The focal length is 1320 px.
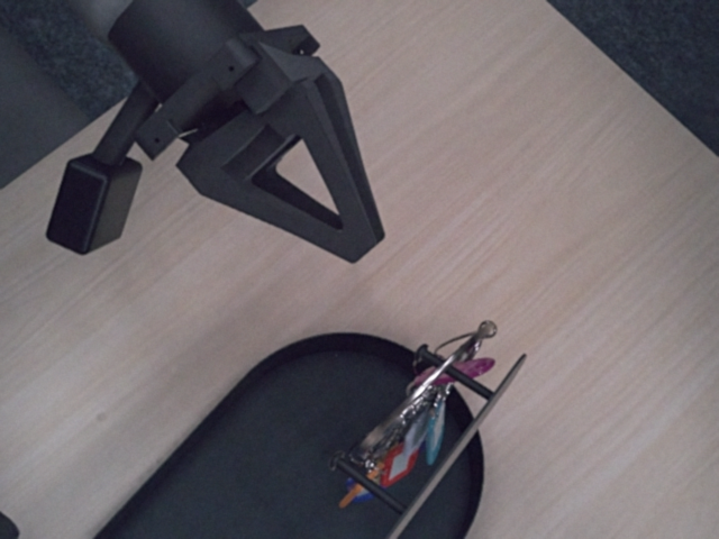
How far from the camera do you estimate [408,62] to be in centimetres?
86.5

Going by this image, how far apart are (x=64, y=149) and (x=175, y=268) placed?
4.13 inches

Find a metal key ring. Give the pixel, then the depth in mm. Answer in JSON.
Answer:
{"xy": [412, 419], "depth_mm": 671}

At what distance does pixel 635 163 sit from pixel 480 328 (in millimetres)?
265

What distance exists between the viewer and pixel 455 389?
750 mm

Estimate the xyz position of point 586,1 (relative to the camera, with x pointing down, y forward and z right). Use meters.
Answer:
(-0.354, 1.745, 0.301)

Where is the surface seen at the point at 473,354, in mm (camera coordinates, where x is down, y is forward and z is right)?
(42, 651, 56)

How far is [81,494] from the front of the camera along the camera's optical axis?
2.418ft

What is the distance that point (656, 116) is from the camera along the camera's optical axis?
870 millimetres

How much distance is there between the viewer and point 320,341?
2.508ft

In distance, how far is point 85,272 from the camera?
0.79 metres

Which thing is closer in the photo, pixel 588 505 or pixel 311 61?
pixel 311 61

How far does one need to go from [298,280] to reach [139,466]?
5.76 inches

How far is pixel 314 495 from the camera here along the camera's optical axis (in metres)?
0.75

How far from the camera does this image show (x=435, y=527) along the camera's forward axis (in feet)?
2.46

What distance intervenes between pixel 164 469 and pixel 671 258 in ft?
1.12

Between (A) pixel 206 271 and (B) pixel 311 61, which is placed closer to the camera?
(B) pixel 311 61

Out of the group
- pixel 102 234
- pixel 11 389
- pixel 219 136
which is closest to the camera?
pixel 219 136
